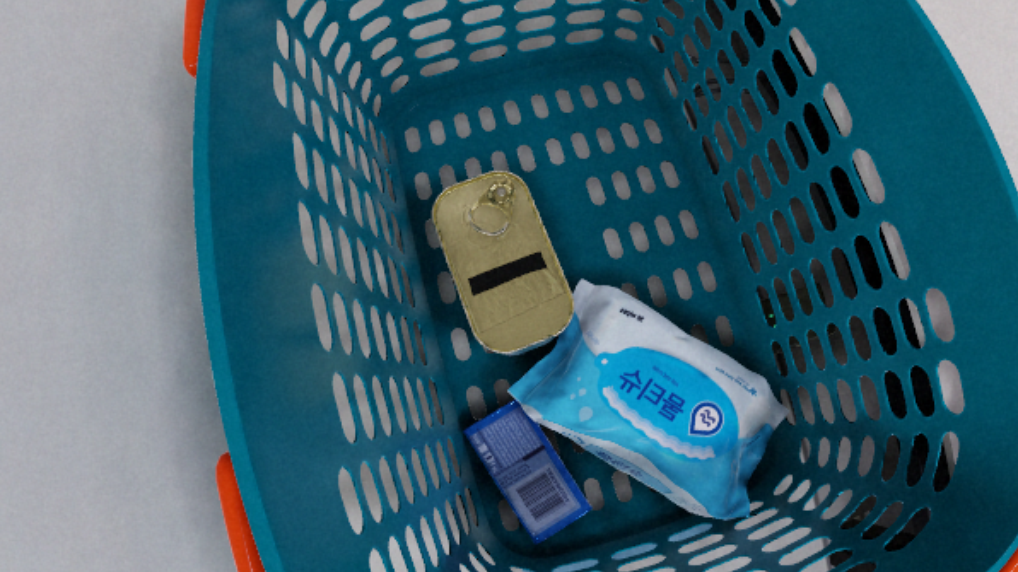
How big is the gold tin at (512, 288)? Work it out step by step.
True size ~ 10.2 cm
Opposite edges: (469, 179), (536, 348)
Apparent size = sqrt((536 - 469)**2 + (348 - 179)**2) = 182 px
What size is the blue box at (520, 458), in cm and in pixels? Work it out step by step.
True size ~ 7.8 cm
Opposite edges: (491, 413), (564, 527)
Apparent size = sqrt((564 - 491)**2 + (527 - 413)**2) = 135 px
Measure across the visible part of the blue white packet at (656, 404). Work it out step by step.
True size ~ 8.5 cm
Opposite edges: (618, 469), (696, 338)
Apparent size = sqrt((696 - 618)**2 + (469 - 338)**2) = 152 px
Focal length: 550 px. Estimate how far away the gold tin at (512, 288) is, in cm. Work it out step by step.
Depth = focal length * true size / apparent size = 550 * 10.2 / 182 = 30.8 cm
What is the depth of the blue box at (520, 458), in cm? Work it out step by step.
Depth = focal length * true size / apparent size = 550 * 7.8 / 135 = 31.8 cm
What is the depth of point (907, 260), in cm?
19.1
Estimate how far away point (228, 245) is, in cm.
13.5
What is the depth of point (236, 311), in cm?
13.2
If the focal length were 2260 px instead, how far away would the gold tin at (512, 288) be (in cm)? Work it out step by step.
Depth = focal length * true size / apparent size = 2260 * 10.2 / 182 = 126.7 cm
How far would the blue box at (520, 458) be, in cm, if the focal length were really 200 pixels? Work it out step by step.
Depth = focal length * true size / apparent size = 200 * 7.8 / 135 = 11.6 cm
